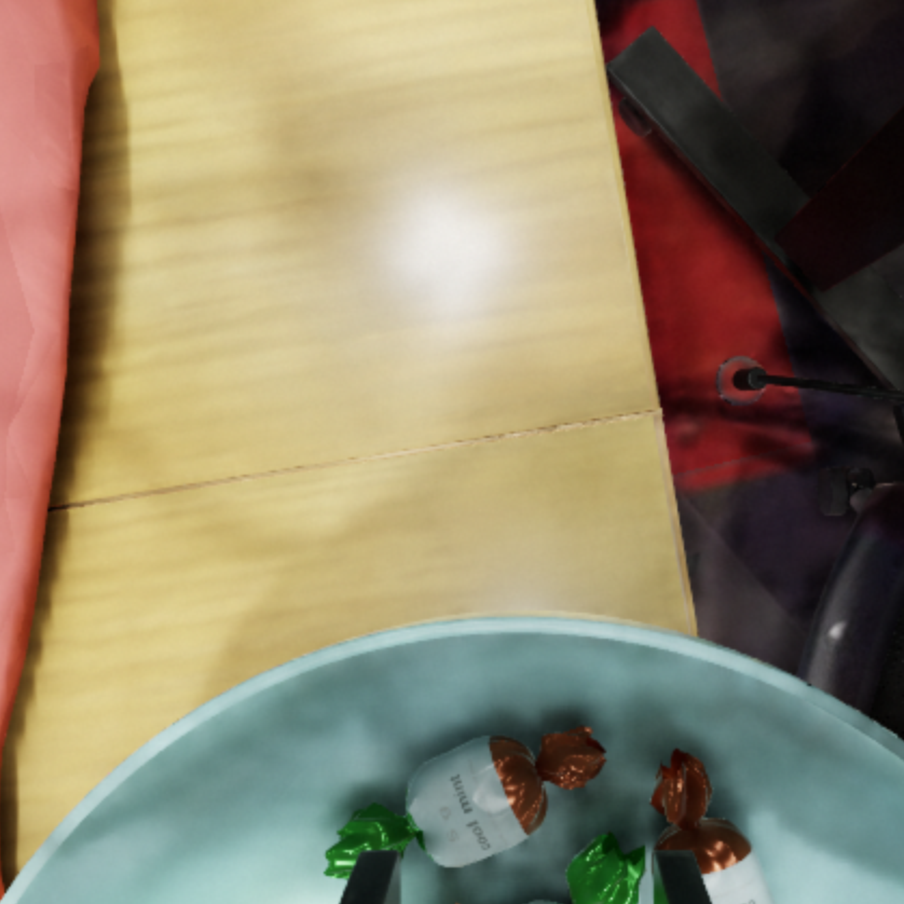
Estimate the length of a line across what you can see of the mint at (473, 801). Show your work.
True span ≈ 6.2 cm
Edge pixels: (323, 871), (599, 743)
Span in pixels = √((599 - 323)² + (871 - 743)²) = 304 px
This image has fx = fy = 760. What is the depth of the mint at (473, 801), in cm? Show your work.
Depth = focal length × true span / span in pixels = 760 × 6.2 / 304 = 15.5 cm
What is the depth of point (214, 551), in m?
0.173
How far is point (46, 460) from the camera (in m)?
0.163
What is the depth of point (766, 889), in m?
0.152
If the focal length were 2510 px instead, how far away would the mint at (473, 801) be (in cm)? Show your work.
Depth = focal length × true span / span in pixels = 2510 × 6.2 / 304 = 51.2 cm
